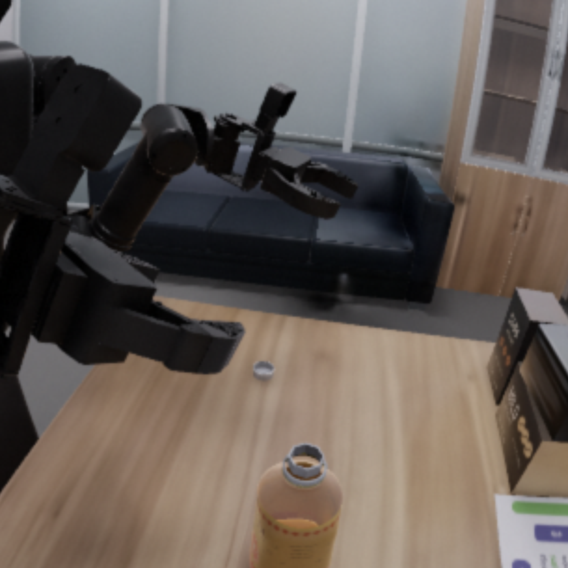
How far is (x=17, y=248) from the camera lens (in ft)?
0.800

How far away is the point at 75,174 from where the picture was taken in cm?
22.0

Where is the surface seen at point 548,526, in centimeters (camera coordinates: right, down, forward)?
(31.1, 28.7, 44.2)

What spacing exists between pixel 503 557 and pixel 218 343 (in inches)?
15.68

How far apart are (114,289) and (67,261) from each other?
3.6cm

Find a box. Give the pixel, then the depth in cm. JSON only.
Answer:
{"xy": [565, 475], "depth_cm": 46.3}

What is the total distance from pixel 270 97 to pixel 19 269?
493 millimetres

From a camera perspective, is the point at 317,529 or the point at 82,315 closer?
the point at 82,315

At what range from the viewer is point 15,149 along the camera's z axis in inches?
18.40

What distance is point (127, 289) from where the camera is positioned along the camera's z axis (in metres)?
0.251

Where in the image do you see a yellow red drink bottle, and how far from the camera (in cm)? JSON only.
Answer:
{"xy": [300, 557], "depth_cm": 33.1}

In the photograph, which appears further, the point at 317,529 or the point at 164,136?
the point at 164,136

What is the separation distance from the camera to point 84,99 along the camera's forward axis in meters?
0.208

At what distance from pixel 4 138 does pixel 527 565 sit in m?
0.739

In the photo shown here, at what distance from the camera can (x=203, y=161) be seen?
0.702 metres

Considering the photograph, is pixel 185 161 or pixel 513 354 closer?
pixel 513 354

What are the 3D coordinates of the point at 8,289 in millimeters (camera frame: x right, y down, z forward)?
(-165, 4, 249)

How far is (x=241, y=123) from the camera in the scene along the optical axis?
27.12 inches

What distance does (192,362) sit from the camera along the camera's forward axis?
0.278 meters
